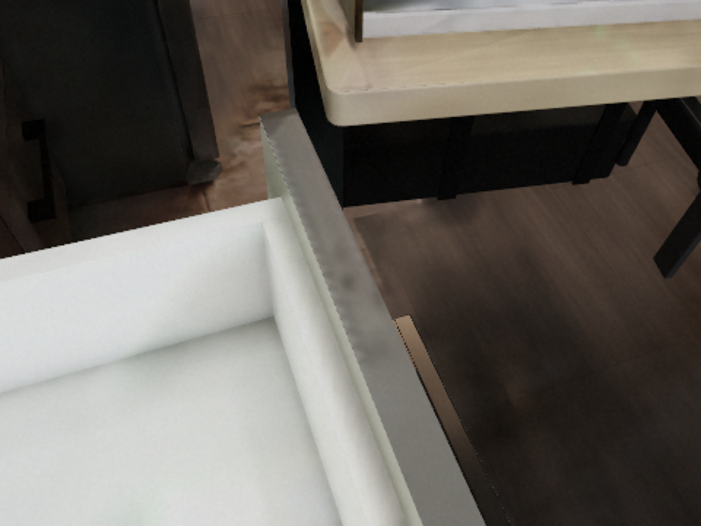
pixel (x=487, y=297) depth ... 123 cm
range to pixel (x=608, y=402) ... 110 cm
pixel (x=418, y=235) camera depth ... 132 cm
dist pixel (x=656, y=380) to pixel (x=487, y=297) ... 36 cm
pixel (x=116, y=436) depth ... 32 cm
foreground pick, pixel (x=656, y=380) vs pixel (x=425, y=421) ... Pixel (x=425, y=421)
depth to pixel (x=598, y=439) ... 105 cm
